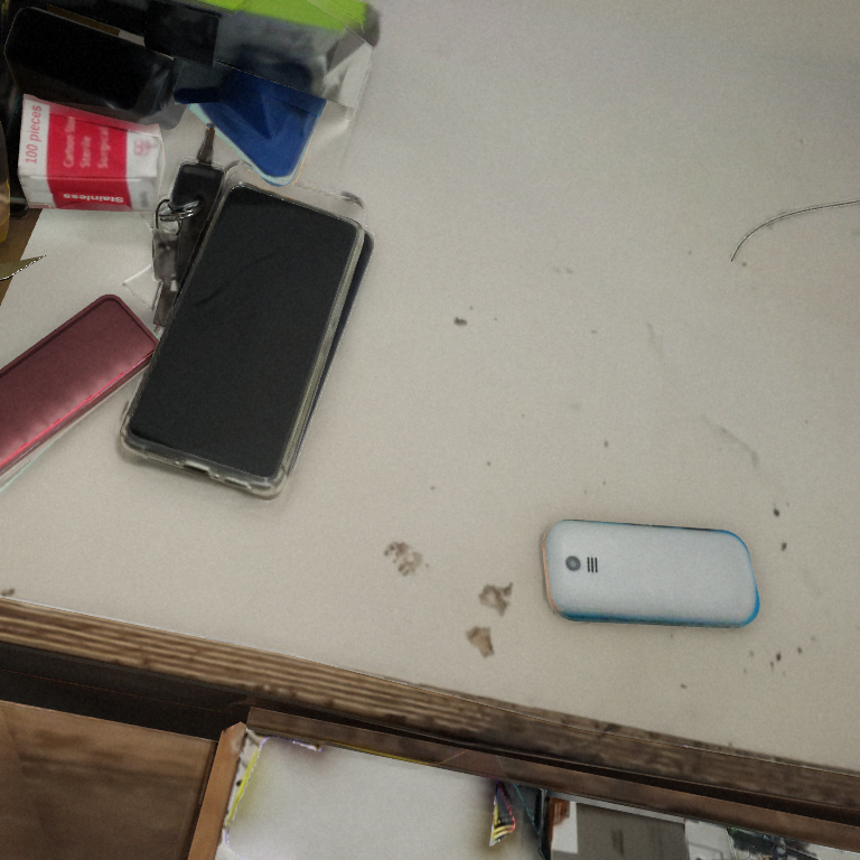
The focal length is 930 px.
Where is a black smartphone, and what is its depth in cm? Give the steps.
Location: (256, 308)
Opposite edges: (172, 312), (324, 365)
Size in pixels = sqrt((324 - 172)^2 + (365 - 312)^2) = 161 px
Real size ≈ 9.1 cm
Distance = focal length * real size / size in pixels = 930 * 9.1 / 161 = 52.6 cm
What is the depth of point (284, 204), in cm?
56.1
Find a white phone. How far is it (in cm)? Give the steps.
Location: (681, 592)
Opposite edges: (544, 569), (754, 578)
Size in pixels = sqrt((754 - 544)^2 + (578 - 569)^2) = 210 px
Real size ≈ 11.9 cm
Distance = focal length * real size / size in pixels = 930 * 11.9 / 210 = 52.7 cm
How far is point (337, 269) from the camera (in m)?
0.547
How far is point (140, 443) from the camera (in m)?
0.484
